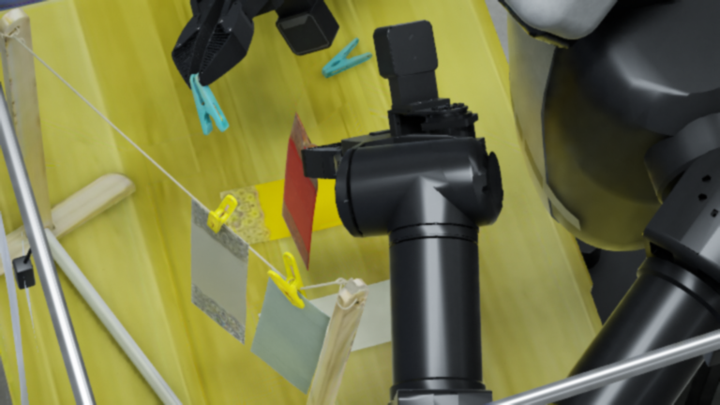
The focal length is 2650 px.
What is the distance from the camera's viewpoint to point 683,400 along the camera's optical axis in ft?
10.09

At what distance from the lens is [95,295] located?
2.76 meters

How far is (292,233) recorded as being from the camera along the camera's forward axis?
107.35 inches

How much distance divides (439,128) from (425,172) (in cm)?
10.5

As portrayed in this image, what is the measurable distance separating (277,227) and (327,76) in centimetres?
19.5

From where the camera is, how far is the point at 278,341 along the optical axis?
2.48 meters

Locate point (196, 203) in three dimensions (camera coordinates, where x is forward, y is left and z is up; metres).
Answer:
(2.377, 0.147, -0.001)

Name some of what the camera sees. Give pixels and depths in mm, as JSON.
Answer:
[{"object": "wooden drying stand", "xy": [11, 65], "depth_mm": 2463}, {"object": "yellow clothes clip", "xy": [226, 208], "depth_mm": 2354}, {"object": "grey-green rectangular strip", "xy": [275, 338], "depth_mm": 2479}, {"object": "red rectangular strip", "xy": [292, 210], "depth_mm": 2692}, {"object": "teal clothes clip", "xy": [202, 98], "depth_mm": 2419}]

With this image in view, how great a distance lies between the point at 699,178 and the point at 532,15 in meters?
0.19

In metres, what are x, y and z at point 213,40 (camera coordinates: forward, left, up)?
(2.434, 0.135, 0.148)

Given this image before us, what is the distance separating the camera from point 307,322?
2.39 metres

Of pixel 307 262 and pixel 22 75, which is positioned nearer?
pixel 22 75

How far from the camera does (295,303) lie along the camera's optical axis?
235.5cm

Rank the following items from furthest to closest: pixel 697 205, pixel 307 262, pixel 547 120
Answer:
1. pixel 307 262
2. pixel 547 120
3. pixel 697 205

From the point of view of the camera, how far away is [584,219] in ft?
8.00

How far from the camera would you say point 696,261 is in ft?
7.06

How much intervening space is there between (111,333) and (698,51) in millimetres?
788

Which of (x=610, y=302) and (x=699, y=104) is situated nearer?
(x=699, y=104)
